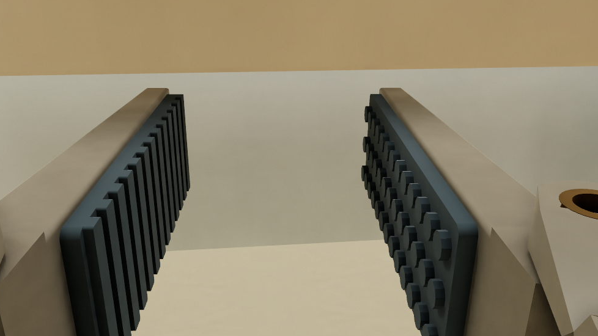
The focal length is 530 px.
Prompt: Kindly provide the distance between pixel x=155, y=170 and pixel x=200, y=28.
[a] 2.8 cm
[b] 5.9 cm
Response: a

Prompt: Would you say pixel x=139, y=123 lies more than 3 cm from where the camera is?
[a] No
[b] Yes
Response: b

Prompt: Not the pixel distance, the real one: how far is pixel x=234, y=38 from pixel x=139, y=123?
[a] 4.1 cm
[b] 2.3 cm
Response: b

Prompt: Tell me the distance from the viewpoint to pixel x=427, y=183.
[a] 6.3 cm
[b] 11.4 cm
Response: a

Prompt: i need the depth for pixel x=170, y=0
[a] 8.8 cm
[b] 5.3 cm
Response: a

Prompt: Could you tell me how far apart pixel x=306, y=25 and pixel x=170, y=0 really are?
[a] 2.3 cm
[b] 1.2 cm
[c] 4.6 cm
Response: a

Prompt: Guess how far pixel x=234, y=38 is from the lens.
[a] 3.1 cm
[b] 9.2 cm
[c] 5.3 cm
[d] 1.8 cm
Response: b

